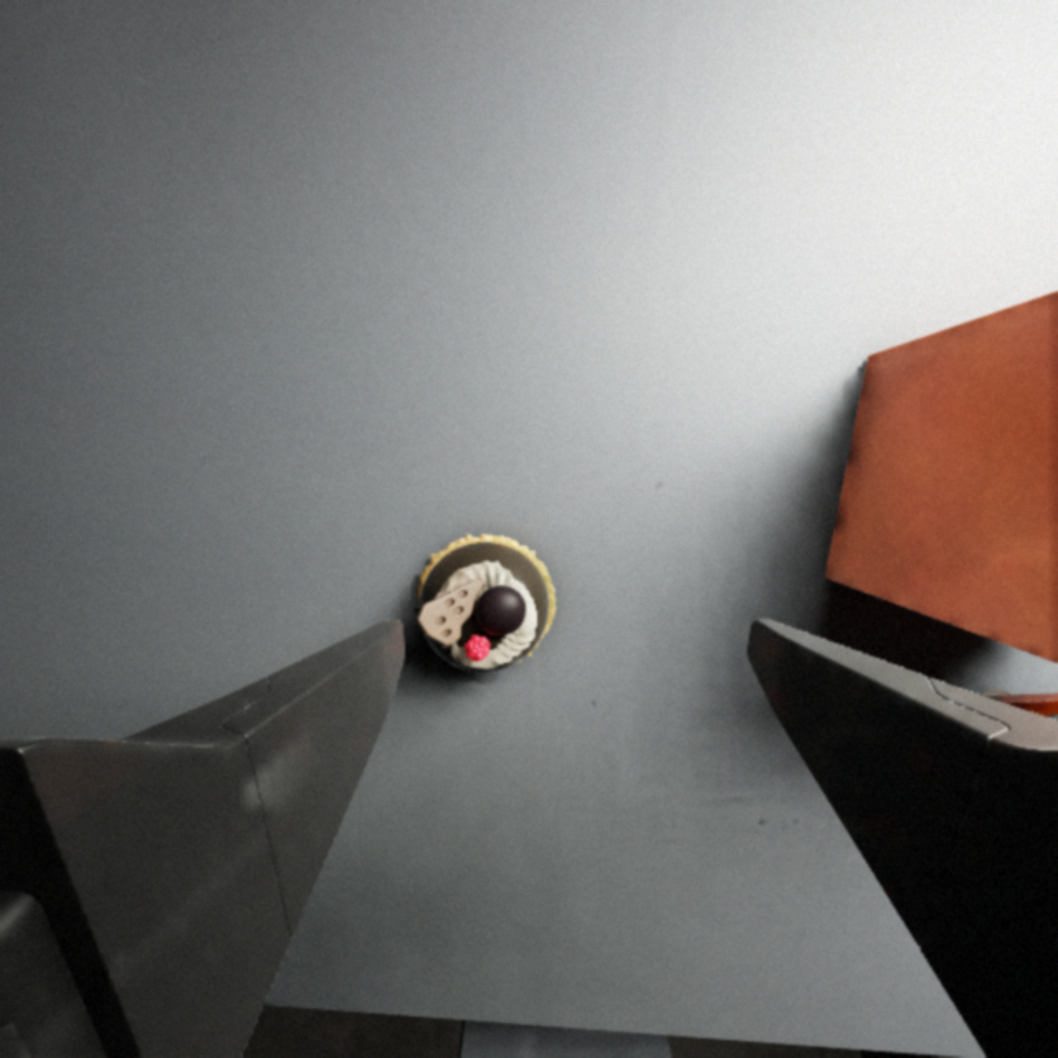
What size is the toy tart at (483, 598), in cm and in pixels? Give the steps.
Actual size ≈ 6.0 cm
Edge pixels: (451, 543), (520, 661)
Apparent size = √((520 − 451)² + (661 − 543)²) = 137 px
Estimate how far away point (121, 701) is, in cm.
21.6
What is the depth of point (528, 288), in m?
0.19
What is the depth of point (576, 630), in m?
0.21
